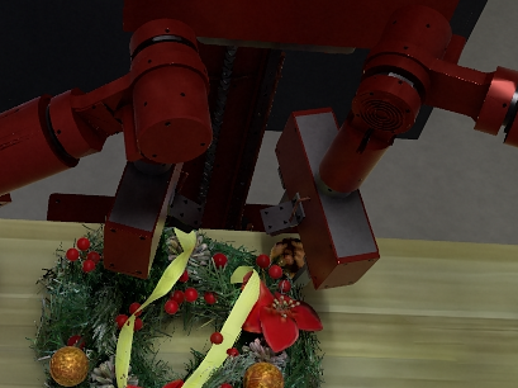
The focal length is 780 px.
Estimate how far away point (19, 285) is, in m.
0.888
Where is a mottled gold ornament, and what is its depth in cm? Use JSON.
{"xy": [264, 381], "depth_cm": 75.0}
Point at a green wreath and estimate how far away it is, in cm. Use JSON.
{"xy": [115, 297], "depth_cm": 81.0}
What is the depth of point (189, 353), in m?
0.858
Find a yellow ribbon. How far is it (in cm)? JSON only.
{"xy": [229, 336], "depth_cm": 80.7}
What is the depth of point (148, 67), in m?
0.550
